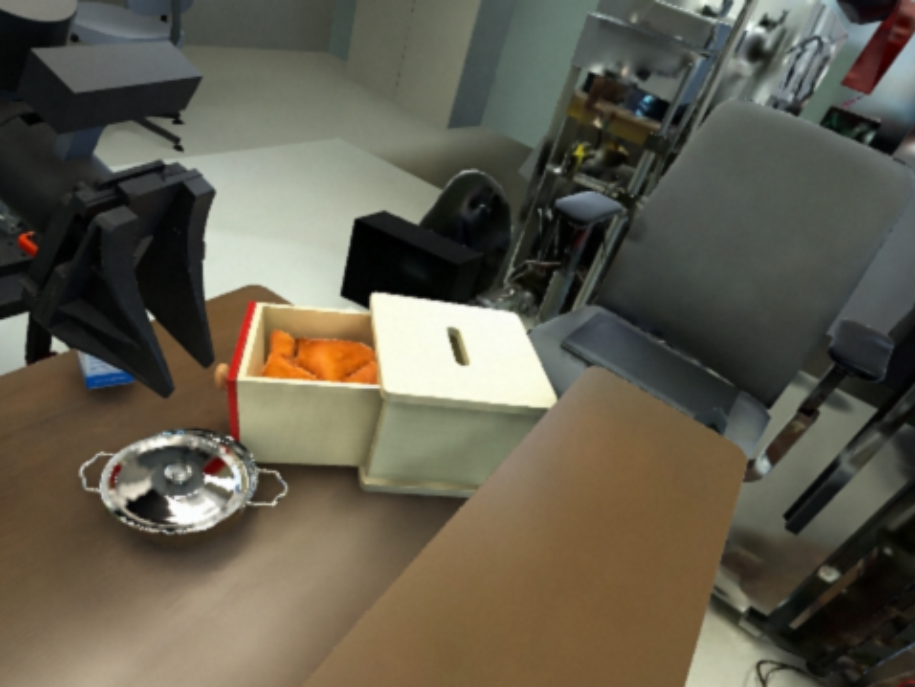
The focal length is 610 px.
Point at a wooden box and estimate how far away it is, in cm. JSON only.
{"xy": [429, 441], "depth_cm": 50.5}
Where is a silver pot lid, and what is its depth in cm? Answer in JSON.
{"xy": [163, 475], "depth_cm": 43.7}
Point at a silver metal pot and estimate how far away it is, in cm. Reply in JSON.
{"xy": [203, 538], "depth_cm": 43.5}
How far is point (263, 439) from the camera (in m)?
0.497
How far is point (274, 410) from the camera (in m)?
0.480
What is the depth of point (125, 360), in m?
0.378
